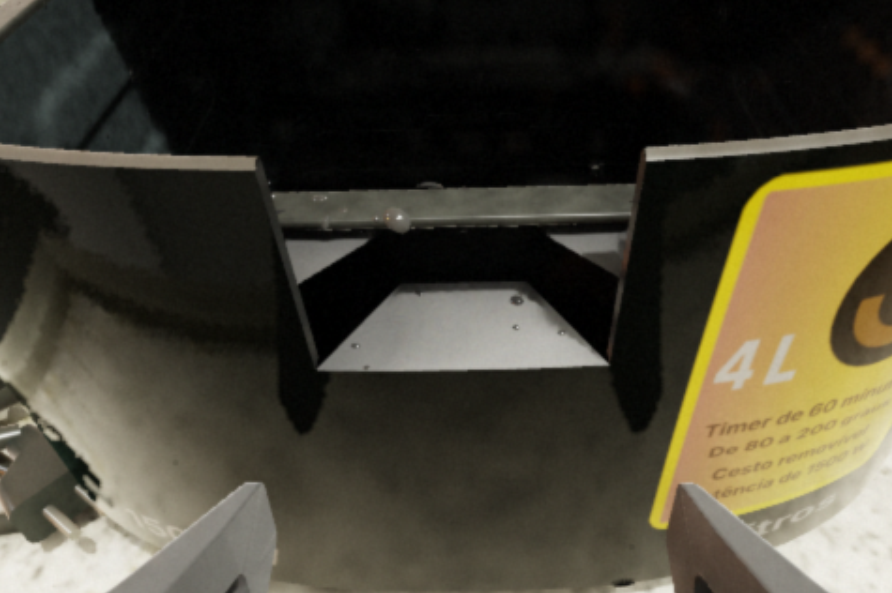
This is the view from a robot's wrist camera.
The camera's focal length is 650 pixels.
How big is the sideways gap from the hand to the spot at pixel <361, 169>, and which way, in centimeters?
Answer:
4.7 centimeters left
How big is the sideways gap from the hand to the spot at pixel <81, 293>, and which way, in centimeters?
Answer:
5.7 centimeters left
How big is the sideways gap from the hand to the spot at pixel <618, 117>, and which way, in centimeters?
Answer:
6.5 centimeters right
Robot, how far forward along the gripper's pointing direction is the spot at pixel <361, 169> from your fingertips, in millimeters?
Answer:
Approx. 190 millimeters
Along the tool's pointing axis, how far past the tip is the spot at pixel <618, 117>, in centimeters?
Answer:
Approx. 22.7 centimeters
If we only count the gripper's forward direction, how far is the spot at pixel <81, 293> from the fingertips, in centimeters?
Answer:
Approx. 0.6 centimeters
